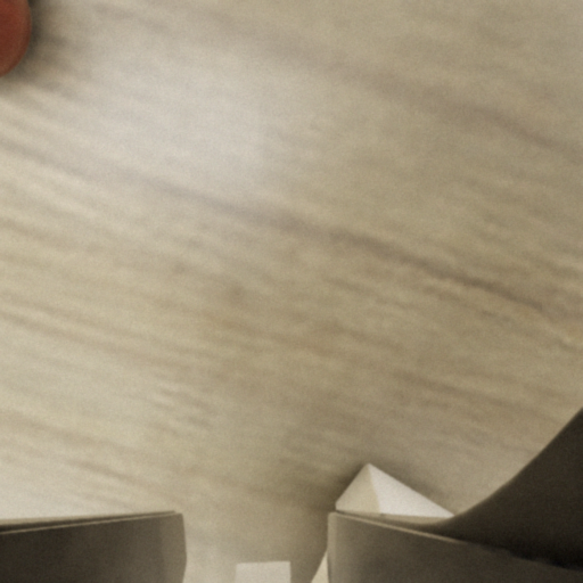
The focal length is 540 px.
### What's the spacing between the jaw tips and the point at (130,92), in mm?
90 mm.

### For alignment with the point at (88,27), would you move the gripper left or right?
The point at (88,27)? left.

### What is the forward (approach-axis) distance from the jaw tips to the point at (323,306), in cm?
3.7 cm in the pointing direction.

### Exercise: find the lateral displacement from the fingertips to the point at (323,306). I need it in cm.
From here, 1.4 cm to the right.

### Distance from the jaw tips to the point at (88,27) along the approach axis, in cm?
About 4.5 cm.

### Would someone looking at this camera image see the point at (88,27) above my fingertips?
Yes.

